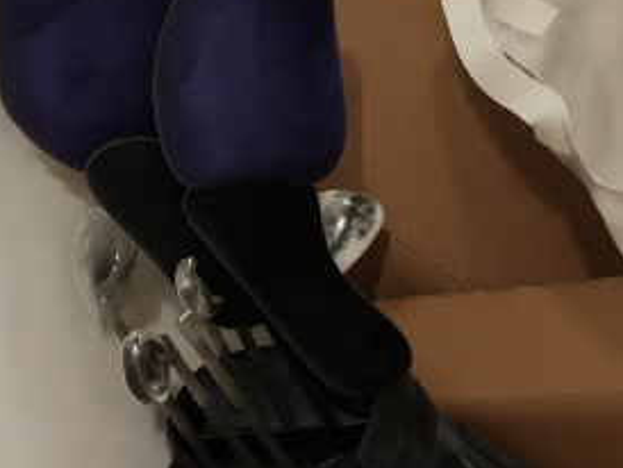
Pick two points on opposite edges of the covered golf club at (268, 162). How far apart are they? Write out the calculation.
Actual size ≈ 9.9 cm
Edges: (179, 180), (342, 148)
Size in the image = √((342 − 179)² + (180 − 148)²) = 166 px
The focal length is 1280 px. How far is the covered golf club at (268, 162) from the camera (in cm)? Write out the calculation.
Depth = focal length × actual size ÷ size in the image = 1280 × 9.9 ÷ 166 = 76.3 cm
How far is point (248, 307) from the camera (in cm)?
84.8
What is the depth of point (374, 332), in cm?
80.2
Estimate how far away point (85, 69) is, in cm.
78.4
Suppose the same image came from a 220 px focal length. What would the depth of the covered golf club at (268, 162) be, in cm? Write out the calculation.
Depth = focal length × actual size ÷ size in the image = 220 × 9.9 ÷ 166 = 13.1 cm
